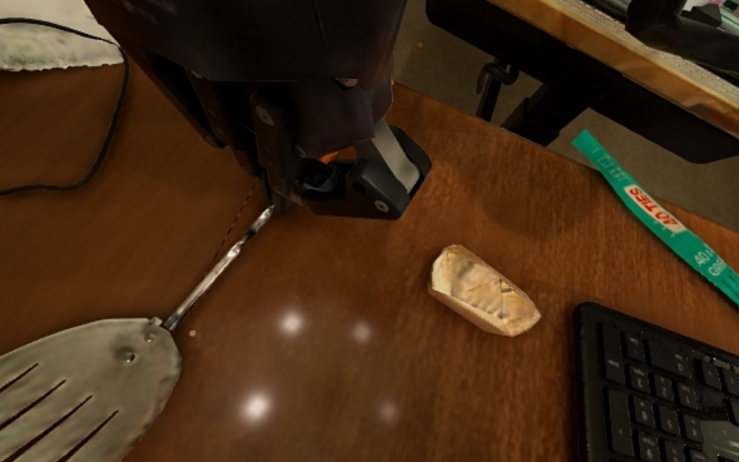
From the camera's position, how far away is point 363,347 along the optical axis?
0.178 meters

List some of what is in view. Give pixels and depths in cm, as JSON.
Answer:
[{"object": "long green package", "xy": [639, 207], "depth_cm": 26.2}, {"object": "black cable", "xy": [83, 182], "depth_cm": 17.0}, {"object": "small tan block", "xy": [500, 299], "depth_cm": 17.6}]

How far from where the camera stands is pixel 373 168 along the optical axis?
0.100 metres

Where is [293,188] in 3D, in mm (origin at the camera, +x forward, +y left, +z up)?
(149, 36, 21)

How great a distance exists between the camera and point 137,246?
0.568 ft

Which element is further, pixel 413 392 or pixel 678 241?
pixel 678 241

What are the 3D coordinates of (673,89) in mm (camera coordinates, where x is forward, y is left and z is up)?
(425, -444, 207)

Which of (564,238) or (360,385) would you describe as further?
(564,238)

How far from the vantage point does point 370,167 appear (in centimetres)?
9.9

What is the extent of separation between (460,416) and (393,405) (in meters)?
0.042

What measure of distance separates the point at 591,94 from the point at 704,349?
1.419ft

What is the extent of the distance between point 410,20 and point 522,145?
61.52 inches

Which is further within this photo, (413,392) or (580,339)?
(580,339)

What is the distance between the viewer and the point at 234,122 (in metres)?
0.112

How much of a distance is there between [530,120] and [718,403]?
0.500 metres

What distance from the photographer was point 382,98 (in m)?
0.088

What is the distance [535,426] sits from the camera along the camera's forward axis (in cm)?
18.1

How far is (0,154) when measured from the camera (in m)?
0.176
